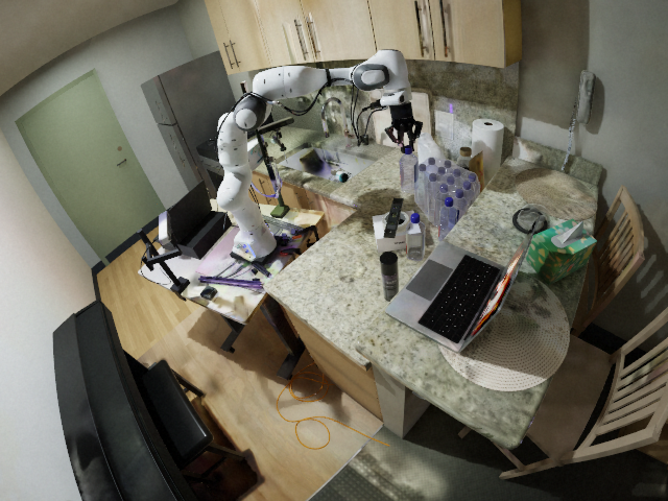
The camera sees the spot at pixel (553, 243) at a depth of 26.3 inches.
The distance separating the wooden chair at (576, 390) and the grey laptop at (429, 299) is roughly 26.2 inches.
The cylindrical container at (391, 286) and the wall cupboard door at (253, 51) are 67.5 inches apart.
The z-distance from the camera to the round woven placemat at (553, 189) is 38.5 inches.
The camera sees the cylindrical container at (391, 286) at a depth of 34.2 inches.
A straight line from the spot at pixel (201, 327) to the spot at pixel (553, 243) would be 87.4 inches long.
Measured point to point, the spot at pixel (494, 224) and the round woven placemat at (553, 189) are 15.7 inches apart.
